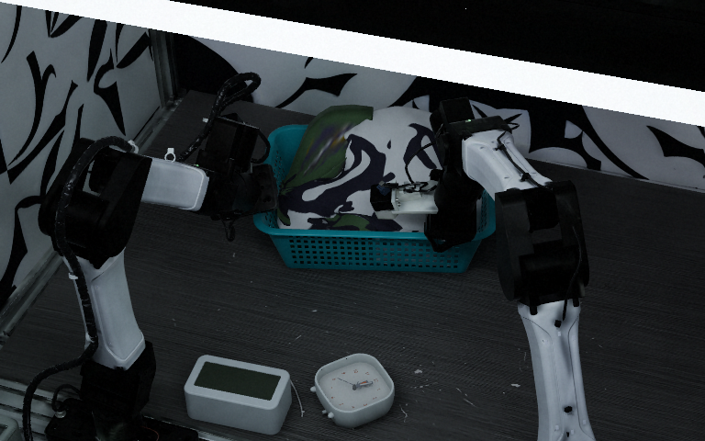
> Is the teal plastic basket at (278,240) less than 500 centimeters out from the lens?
Yep
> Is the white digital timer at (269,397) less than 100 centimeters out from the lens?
Nope
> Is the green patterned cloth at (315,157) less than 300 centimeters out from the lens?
Yep
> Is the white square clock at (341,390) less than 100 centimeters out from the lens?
Nope
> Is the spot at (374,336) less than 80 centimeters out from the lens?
Nope
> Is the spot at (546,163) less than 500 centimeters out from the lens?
Yep
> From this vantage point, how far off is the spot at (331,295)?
207 centimeters
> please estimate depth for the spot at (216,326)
203 centimeters
